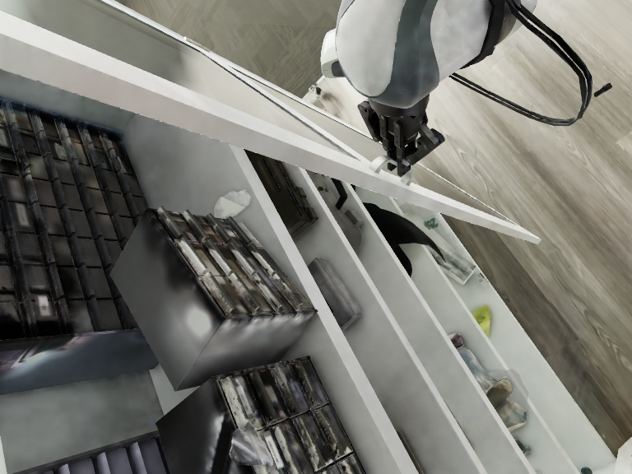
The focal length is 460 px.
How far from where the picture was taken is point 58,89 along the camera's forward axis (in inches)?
35.22

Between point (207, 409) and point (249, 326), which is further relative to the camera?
point (249, 326)

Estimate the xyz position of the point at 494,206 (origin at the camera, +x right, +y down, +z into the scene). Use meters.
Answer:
(0.649, -0.109, 1.672)

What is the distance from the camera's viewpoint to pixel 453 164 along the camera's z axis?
1.776 meters

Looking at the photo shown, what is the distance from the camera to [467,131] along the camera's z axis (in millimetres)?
1753

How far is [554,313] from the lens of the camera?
1533 millimetres

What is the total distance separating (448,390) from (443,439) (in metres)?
0.212

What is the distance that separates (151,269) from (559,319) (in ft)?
4.528

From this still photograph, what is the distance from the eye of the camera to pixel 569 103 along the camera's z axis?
155.7cm

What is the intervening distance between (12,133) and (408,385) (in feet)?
2.813

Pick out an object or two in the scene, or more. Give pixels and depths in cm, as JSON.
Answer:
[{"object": "cabinet door", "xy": [90, 42], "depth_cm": 38.7}, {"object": "small crumpled bag", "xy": [239, 202], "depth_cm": 81.0}]

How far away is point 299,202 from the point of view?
1.005 meters

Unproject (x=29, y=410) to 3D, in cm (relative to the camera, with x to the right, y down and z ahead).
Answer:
(-45.5, 27.5, 73.1)

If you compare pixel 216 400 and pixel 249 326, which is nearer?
pixel 216 400

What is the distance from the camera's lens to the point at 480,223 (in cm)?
96.2

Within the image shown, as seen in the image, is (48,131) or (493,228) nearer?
(48,131)

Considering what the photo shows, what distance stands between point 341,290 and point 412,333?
25.1cm

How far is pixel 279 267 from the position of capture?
2.412 feet
